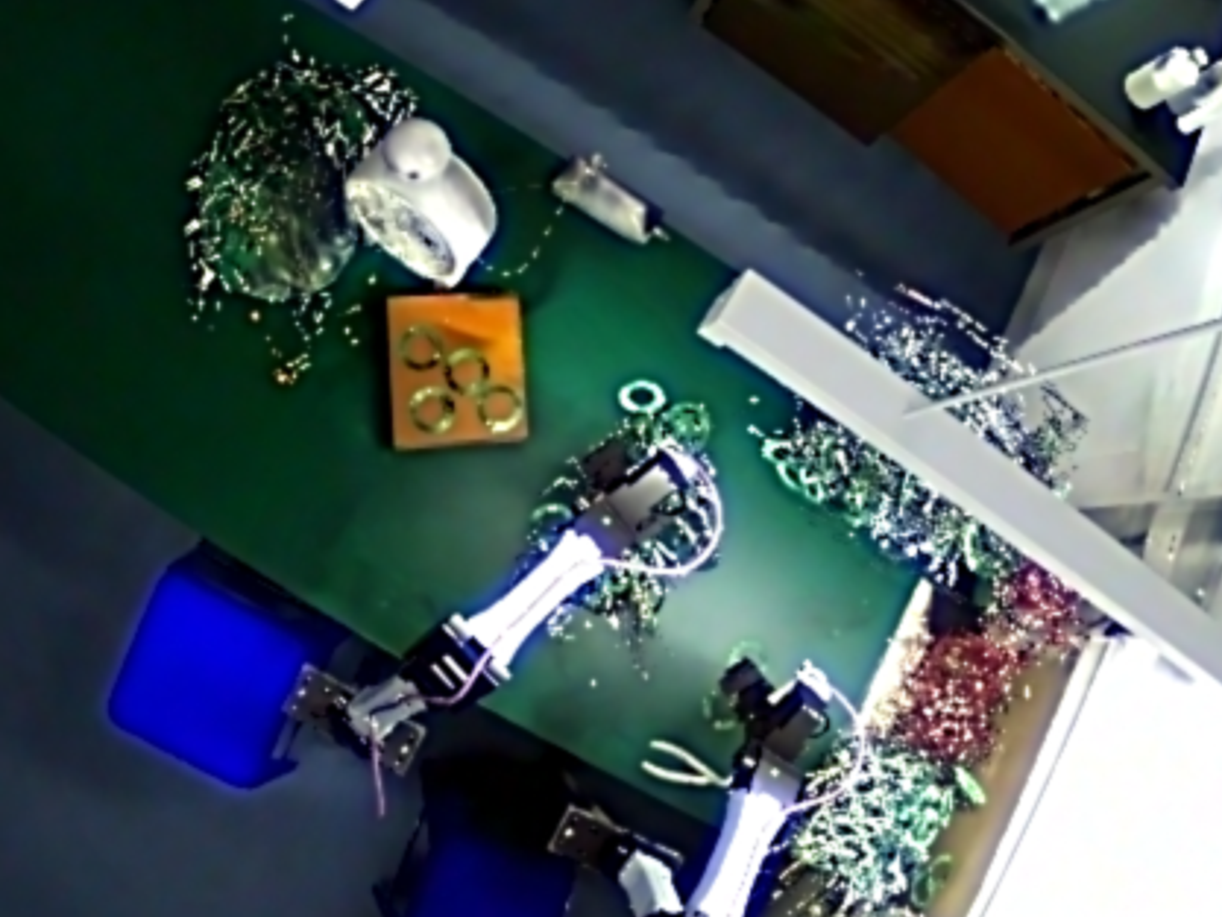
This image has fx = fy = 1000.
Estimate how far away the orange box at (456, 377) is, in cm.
150.0
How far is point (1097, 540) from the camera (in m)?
0.732
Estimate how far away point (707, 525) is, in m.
1.581
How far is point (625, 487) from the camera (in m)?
1.205
